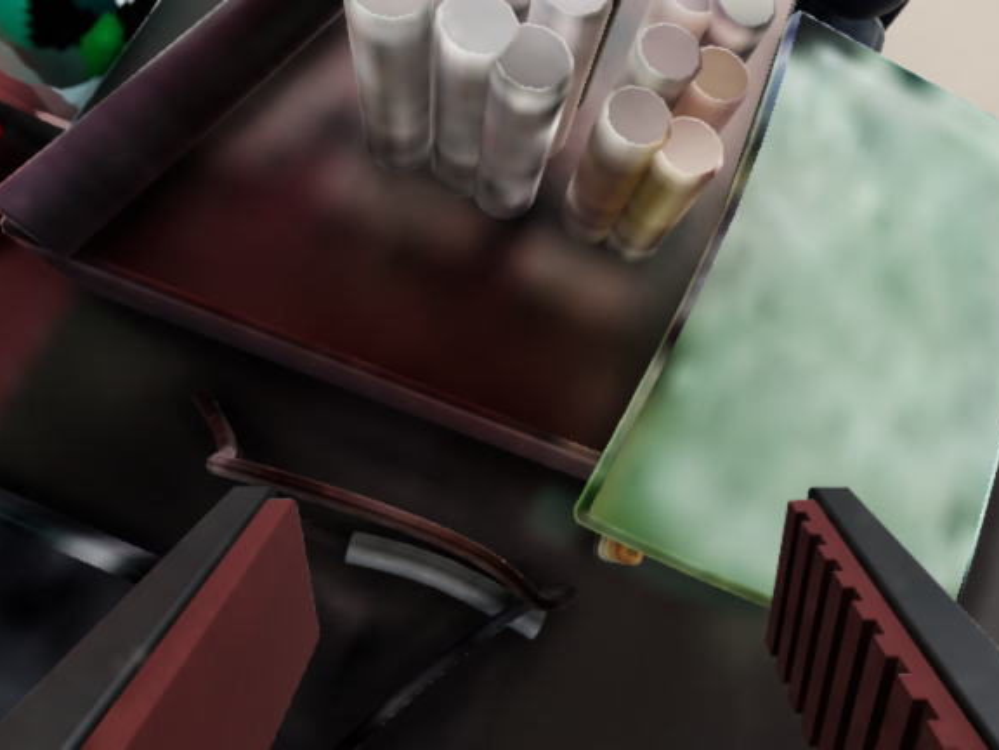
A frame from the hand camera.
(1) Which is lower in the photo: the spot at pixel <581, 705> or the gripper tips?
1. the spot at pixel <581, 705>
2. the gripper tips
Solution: 1
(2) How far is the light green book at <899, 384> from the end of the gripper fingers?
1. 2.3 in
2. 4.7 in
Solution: 2
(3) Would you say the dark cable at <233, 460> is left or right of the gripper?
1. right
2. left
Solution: 2
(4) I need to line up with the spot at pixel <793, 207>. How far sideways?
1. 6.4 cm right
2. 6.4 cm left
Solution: 1
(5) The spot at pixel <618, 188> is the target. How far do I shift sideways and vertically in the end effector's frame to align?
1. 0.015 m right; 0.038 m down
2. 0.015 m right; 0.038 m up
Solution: 2
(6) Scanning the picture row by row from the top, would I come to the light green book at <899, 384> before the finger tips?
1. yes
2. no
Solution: 1
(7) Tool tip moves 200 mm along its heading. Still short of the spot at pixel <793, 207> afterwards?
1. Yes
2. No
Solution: 2
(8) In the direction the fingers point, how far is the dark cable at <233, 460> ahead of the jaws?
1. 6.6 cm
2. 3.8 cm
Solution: 2
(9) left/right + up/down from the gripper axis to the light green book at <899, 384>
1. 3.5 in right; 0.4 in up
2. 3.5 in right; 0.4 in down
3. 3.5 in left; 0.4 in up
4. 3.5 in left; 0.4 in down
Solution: 2
